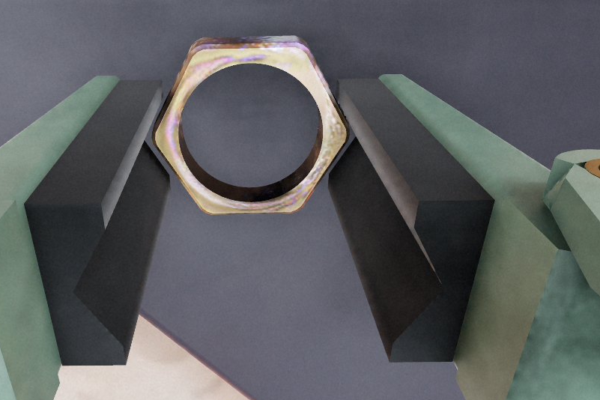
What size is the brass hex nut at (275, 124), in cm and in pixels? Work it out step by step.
Actual span: about 3.4 cm
Endpoints: (153, 127), (347, 123)
Span in the image = sqrt((347 - 153)^2 + (127 - 123)^2) = 194 px
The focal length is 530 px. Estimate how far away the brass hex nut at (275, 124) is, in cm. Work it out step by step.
Distance = focal length * actual span / span in the image = 530 * 3.4 / 194 = 9.3 cm
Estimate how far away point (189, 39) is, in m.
0.12
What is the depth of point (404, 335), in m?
0.06
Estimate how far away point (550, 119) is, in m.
0.13
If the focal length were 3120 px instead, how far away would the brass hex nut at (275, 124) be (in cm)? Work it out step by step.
Distance = focal length * actual span / span in the image = 3120 * 3.4 / 194 = 54.7 cm
